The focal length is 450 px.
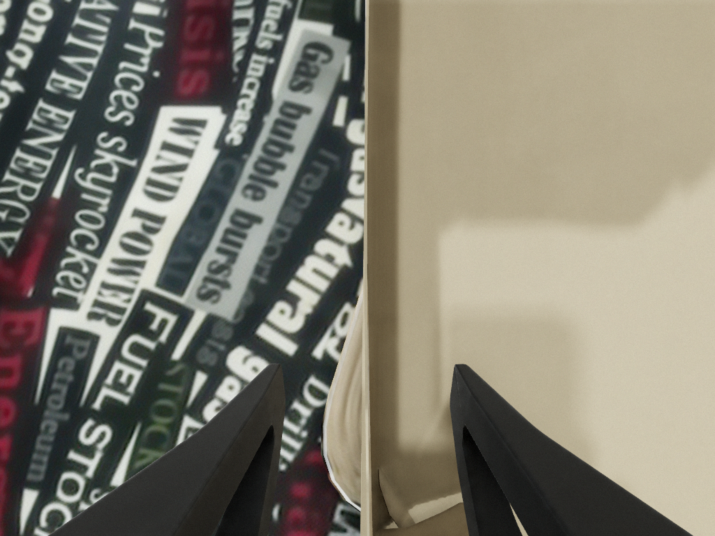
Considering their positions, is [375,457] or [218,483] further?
[375,457]

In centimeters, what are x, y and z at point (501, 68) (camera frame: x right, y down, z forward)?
(5.5, -7.6, 17.0)

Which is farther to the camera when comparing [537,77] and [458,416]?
[537,77]

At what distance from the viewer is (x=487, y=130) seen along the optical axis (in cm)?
17.0

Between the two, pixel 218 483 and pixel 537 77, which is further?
pixel 537 77

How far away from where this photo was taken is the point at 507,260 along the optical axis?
169 mm

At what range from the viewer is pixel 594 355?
6.60 inches

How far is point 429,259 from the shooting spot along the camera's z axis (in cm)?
16.9

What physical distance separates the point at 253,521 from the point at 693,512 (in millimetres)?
167

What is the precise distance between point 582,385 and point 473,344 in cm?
4.3

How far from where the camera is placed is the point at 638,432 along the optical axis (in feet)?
0.55

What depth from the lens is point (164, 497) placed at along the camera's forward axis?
6.1cm

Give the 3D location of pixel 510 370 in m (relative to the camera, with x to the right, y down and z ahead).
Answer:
(0.057, 0.038, 0.167)

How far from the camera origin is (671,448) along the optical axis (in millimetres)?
167

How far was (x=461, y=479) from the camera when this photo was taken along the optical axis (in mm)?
104

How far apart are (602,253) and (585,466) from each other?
0.400ft

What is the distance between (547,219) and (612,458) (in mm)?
91
